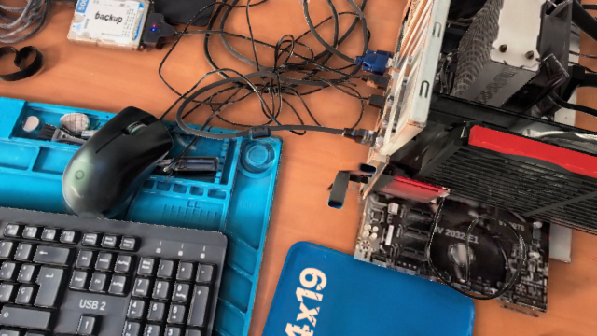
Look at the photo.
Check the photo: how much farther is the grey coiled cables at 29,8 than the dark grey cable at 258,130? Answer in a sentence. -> The depth of the grey coiled cables at 29,8 exceeds that of the dark grey cable at 258,130 by 7.3 centimetres.
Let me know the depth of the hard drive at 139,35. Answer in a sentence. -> From where the picture was taken, the hard drive at 139,35 is about 43.0 centimetres away.
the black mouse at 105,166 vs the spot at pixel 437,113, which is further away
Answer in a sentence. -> Comparing how far the black mouse at 105,166 and the spot at pixel 437,113 are from the camera, the farther is the black mouse at 105,166.
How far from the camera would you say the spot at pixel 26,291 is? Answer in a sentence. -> From the lens, the spot at pixel 26,291 is about 31.9 centimetres away.
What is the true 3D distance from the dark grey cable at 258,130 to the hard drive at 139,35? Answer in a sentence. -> Taking depth into account, the dark grey cable at 258,130 and the hard drive at 139,35 are 22.0 centimetres apart.
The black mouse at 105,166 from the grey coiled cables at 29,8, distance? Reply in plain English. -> Straight-line distance, the black mouse at 105,166 to the grey coiled cables at 29,8: 26.2 centimetres.
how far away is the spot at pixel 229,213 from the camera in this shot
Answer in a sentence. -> Measured from the camera, the spot at pixel 229,213 is 36.7 centimetres away.
